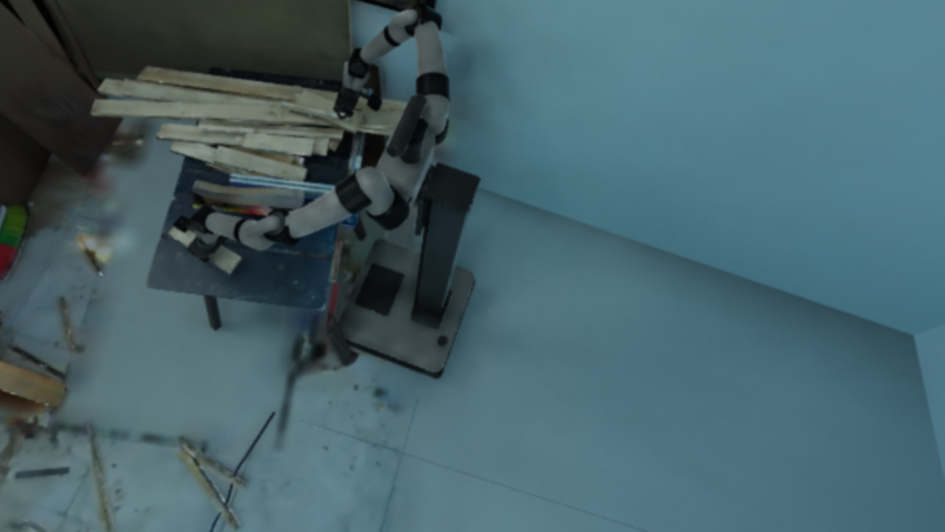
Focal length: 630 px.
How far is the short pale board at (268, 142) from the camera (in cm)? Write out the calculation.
Actual size ~ 23.9 cm
Edges: (244, 140), (312, 147)
Size in pixels = sqrt((312 - 244)**2 + (147 - 140)**2) = 68 px
Distance from the camera = focal length * actual size / size in pixels = 630 * 23.9 / 68 = 221.4 cm
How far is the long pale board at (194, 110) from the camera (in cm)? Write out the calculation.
Actual size ~ 73.4 cm
Edges: (92, 106), (301, 116)
Size in pixels = sqrt((301 - 92)**2 + (116 - 106)**2) = 209 px
Distance from the camera = focal length * actual size / size in pixels = 630 * 73.4 / 209 = 221.3 cm
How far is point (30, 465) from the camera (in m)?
2.499
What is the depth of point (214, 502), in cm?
247.5
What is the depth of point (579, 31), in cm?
202.9
